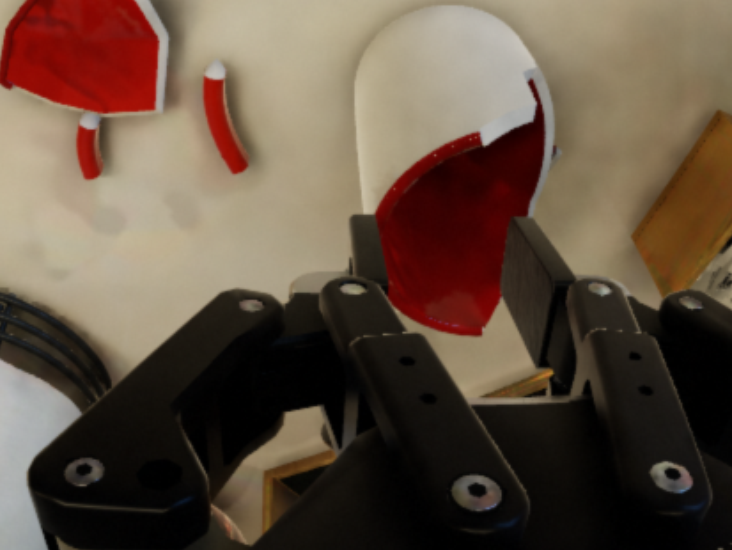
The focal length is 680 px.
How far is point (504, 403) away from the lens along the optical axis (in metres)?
0.10

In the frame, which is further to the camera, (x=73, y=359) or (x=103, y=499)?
(x=73, y=359)

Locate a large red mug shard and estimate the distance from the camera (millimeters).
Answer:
[54,38], 256 millimeters

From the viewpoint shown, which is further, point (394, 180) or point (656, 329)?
point (394, 180)

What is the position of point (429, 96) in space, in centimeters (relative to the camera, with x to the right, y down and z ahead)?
(2.1, -5.8, 21.6)

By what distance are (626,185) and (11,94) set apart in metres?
0.31

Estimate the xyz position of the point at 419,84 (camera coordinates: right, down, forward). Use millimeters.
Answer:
(19, -64, 225)

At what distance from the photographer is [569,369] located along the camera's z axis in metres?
0.13

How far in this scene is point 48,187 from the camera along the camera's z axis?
0.32 metres

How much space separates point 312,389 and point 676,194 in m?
0.28

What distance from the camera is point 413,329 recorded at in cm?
40.8

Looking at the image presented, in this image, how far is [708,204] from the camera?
12.37 inches

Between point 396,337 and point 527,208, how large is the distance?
187 millimetres

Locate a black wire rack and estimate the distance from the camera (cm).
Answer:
(6, 316), 35.0 cm

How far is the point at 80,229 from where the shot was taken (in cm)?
33.5

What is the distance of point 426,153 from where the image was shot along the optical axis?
19.6 cm

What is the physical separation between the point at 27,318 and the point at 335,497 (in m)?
0.36

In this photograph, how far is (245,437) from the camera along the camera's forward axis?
0.12m

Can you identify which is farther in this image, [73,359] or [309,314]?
[73,359]
